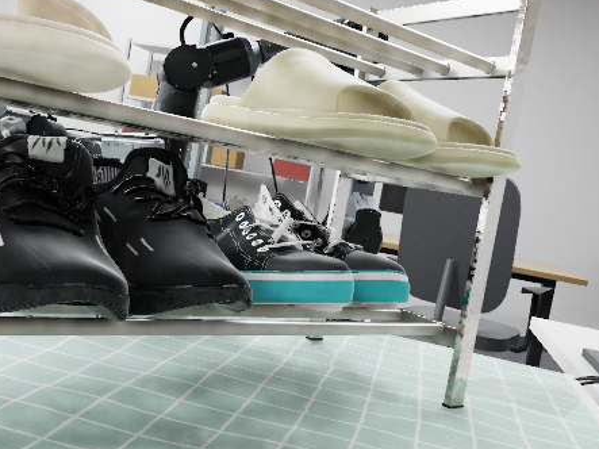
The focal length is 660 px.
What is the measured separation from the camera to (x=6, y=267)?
38.3cm

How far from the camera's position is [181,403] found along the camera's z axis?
20.35 inches

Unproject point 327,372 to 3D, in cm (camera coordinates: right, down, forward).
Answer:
(2.9, 15.1, 67.2)

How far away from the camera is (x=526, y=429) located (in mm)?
606

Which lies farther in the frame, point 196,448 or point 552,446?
point 552,446

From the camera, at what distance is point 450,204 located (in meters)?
2.569

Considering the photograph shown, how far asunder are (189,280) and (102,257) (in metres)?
0.060

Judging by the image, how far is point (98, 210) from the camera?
543 mm

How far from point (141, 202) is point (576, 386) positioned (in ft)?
1.919

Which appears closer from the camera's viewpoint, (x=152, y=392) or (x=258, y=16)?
(x=152, y=392)

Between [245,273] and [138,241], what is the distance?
0.339 feet

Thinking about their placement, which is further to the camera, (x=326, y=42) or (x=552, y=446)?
(x=326, y=42)

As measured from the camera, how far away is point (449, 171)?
60.6cm

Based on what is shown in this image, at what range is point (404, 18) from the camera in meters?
0.736

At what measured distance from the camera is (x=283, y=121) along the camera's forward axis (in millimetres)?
470

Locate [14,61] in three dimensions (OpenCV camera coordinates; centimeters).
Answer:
(-15.1, -8.6, 34.7)

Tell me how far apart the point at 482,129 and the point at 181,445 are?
362 millimetres
